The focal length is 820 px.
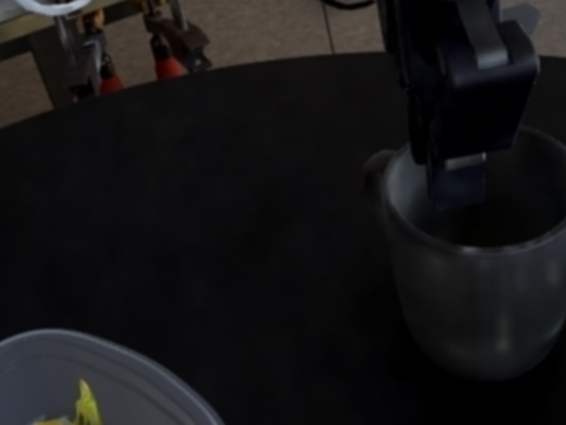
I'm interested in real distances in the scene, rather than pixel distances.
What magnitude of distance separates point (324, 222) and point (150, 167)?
15.2 cm

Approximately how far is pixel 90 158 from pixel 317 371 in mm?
276

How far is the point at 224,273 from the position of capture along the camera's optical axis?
519 millimetres

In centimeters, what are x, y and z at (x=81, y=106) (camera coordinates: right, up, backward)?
(-17.3, 9.0, -69.0)

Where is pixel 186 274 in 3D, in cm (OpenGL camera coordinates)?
(-6.1, -3.9, -52.3)

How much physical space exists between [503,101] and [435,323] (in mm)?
161

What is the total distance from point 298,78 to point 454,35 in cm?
41.2

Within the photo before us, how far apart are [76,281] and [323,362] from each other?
0.18m

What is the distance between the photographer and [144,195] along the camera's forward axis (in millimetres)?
589

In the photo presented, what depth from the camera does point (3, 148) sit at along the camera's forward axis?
2.173 feet

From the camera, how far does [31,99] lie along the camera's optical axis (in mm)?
2179

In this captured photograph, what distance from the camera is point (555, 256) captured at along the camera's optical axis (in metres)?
0.36

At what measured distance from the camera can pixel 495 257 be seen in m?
0.35

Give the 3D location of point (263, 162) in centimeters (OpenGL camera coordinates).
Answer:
(-1.4, 3.6, -59.4)

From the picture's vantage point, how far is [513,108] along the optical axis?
271 millimetres

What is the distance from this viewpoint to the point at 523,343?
398 millimetres

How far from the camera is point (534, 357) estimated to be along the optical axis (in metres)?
0.41
